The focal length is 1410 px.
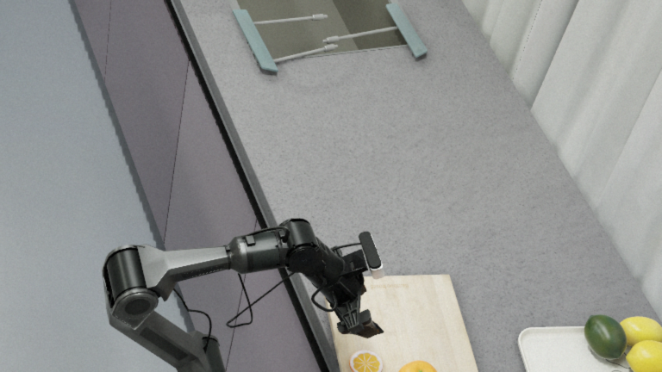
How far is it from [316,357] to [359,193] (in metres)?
0.342

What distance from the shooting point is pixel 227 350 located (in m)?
3.007

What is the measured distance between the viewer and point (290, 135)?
2717 millimetres

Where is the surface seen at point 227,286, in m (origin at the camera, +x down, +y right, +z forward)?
(0.209, -0.217, 2.945)

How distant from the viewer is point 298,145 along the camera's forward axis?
270.3cm

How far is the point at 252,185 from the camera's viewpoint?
8.707 ft

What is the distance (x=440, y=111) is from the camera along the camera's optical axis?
111.81 inches

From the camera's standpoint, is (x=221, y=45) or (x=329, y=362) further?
(x=221, y=45)

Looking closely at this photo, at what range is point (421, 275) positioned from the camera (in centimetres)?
250.6

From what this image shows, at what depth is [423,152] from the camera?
2.749 m

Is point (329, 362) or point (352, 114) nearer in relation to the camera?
point (329, 362)

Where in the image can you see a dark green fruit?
[612,344]

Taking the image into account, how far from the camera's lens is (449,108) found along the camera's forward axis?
112.20 inches

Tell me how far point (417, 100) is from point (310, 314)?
0.600 metres

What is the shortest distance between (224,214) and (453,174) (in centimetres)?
49.1

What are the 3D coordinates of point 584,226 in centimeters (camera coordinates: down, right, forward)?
(7.8, 48.3, 268.6)

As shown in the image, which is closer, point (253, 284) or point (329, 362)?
point (329, 362)

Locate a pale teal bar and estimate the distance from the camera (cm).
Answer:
(252, 33), 288.4 cm

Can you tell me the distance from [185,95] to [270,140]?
0.405 m
